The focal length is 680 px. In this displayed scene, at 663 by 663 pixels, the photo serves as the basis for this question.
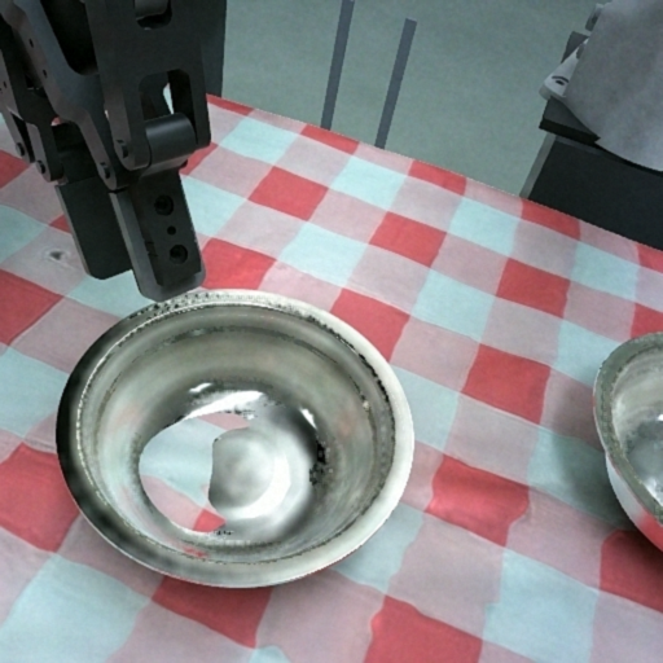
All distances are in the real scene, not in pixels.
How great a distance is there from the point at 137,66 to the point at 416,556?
210 millimetres

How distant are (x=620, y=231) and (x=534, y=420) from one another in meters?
0.303

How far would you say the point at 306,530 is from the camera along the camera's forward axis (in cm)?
27.3

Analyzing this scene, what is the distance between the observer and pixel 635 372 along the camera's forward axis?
326 millimetres

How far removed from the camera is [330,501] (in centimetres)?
28.1

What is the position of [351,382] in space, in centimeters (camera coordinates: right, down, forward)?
(0.9, 2.2, 29.4)

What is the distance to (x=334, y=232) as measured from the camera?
0.408 m

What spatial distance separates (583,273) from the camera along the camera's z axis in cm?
42.4

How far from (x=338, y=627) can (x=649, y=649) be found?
124mm

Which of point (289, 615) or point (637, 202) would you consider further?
point (637, 202)

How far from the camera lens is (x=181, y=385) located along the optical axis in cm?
30.3

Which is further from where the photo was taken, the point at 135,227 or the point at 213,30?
the point at 213,30

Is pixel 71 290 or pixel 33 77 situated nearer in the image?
pixel 33 77

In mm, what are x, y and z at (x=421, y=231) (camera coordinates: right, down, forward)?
(56, -63, 424)

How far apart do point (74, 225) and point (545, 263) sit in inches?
11.36

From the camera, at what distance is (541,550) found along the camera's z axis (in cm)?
28.8

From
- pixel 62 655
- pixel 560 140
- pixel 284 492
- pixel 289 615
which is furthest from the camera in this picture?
pixel 560 140

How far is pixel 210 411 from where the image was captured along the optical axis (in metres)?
0.308

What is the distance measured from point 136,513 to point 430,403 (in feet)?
0.486

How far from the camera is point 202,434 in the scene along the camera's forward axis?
298mm

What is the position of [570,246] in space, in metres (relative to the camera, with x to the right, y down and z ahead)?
(0.155, -0.055, 0.438)

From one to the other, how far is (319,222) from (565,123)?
0.254 metres

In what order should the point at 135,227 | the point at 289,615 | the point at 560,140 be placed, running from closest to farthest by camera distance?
the point at 135,227 → the point at 289,615 → the point at 560,140
